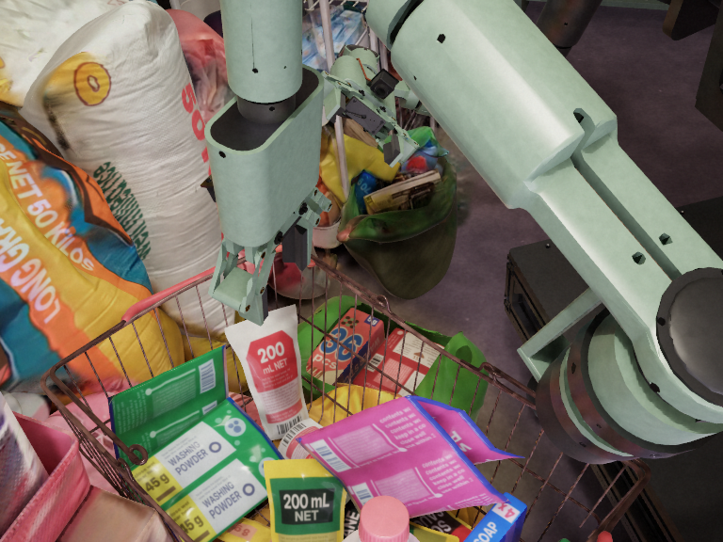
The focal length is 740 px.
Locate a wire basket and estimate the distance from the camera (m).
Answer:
[129,479], 0.580 m

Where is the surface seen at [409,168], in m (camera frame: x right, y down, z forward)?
(0.100, -0.210, 1.514)

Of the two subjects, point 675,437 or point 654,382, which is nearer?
point 654,382

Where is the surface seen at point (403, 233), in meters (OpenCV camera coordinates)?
(0.080, -0.071, 1.414)

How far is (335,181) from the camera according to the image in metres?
1.50

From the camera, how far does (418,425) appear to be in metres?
0.62

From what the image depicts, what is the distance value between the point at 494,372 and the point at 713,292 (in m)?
0.38

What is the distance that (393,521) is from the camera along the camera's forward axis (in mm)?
514

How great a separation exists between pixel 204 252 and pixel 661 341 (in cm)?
96.6

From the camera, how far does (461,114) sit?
1.079 ft

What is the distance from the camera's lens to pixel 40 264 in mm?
931

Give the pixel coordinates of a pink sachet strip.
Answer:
(378, 462)

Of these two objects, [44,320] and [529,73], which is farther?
[44,320]

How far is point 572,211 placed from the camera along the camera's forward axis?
12.45 inches

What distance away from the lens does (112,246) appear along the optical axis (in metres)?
1.03

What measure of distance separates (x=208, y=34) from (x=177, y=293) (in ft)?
2.38

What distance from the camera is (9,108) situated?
39.18 inches

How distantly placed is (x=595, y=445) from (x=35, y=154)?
2.706ft

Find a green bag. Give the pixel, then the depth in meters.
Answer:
[395, 265], 1.526 meters

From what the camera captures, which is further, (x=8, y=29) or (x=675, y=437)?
(x=8, y=29)
